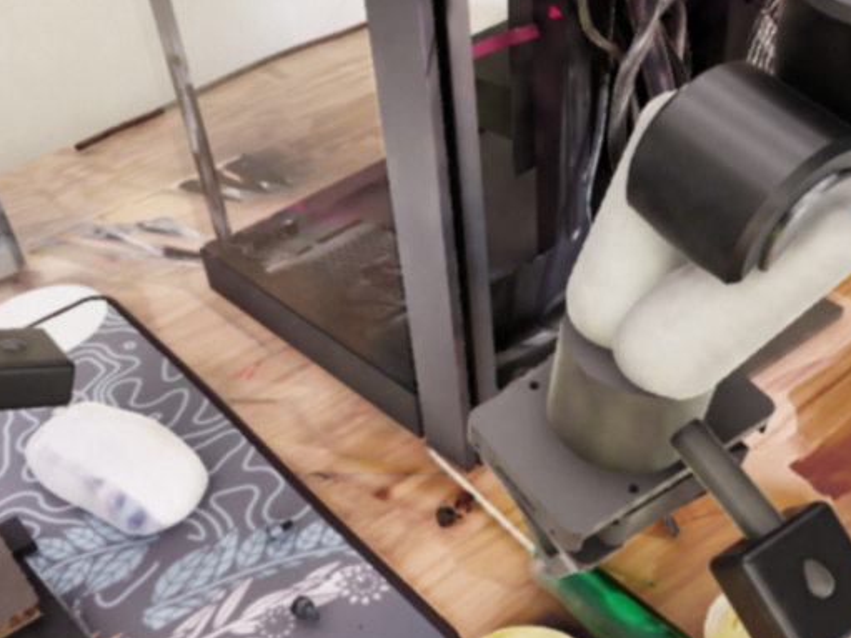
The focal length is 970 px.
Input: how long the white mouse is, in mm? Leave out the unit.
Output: 102
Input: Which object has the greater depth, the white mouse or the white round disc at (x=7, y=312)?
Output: white round disc
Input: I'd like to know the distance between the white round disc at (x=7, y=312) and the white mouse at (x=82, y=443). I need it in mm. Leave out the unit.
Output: 230
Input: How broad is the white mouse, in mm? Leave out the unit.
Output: 59
